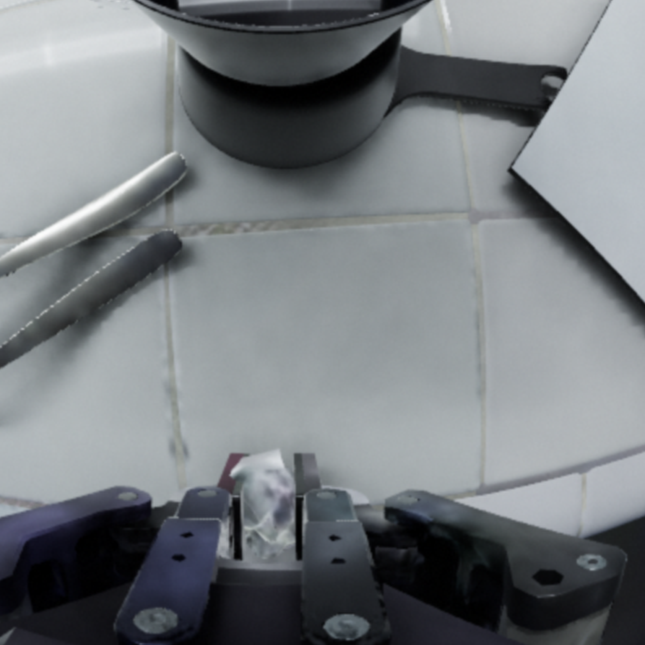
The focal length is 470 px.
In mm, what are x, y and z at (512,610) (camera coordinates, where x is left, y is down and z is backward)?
(-32, 50, -67)

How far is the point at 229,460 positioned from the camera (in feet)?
0.472

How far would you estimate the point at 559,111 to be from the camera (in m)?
0.158

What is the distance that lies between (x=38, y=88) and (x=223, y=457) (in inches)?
6.39

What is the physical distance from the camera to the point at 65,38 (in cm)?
15.0

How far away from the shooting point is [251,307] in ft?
0.527

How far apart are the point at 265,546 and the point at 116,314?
93 millimetres

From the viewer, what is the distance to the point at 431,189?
16.4 cm

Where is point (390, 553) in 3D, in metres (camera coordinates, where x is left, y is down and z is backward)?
(-0.017, 0.056, -0.104)

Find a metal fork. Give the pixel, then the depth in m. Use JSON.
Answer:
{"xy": [132, 267], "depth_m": 0.153}

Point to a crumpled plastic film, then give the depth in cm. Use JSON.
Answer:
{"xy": [272, 494], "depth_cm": 12.6}

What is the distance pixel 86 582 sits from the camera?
92mm

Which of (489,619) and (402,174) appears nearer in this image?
(489,619)

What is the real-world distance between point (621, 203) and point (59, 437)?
23.7 centimetres

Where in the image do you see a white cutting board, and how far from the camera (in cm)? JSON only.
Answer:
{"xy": [614, 114], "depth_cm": 16.0}

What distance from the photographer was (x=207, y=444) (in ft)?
0.529

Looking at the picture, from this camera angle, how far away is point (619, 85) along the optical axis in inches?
6.31

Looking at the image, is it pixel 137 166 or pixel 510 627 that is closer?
pixel 510 627

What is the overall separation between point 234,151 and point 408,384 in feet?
0.333

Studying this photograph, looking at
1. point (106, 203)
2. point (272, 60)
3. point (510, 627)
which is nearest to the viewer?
point (510, 627)
